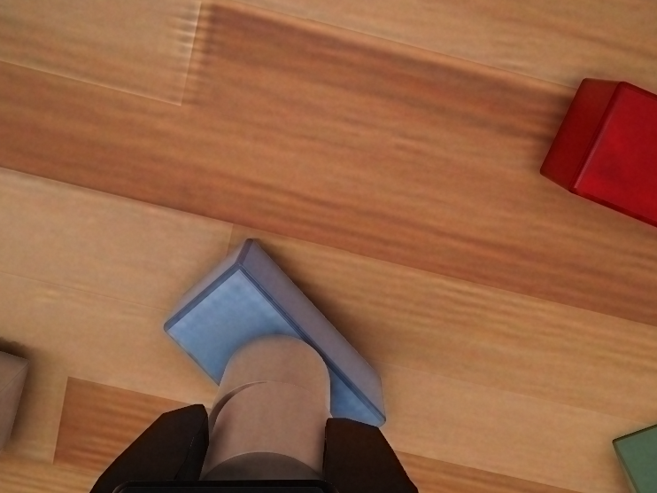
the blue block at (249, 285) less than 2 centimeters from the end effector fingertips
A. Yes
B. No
B. No
